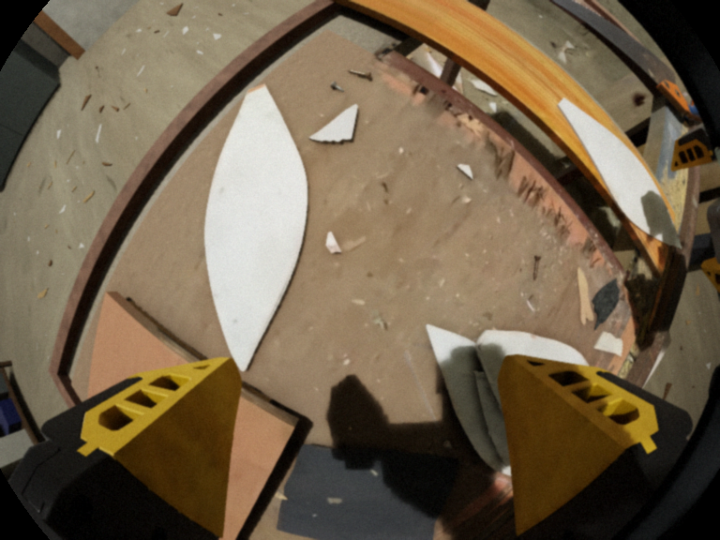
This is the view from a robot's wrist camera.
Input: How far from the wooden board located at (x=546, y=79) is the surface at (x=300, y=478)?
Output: A string stretched from the surface at (x=300, y=478) to the wooden board located at (x=546, y=79) would measure 43.9 cm.
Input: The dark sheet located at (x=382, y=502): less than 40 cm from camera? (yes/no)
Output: yes
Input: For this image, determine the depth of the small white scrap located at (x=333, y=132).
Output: The camera sees the small white scrap located at (x=333, y=132) at a depth of 20.6 cm.
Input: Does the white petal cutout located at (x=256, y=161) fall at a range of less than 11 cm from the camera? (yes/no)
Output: no
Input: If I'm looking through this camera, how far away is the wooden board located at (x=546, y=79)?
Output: In this image, the depth of the wooden board located at (x=546, y=79) is roughly 19.7 cm.
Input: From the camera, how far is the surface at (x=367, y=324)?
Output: From the viewpoint of this photo, the surface at (x=367, y=324) is 20.1 cm away.
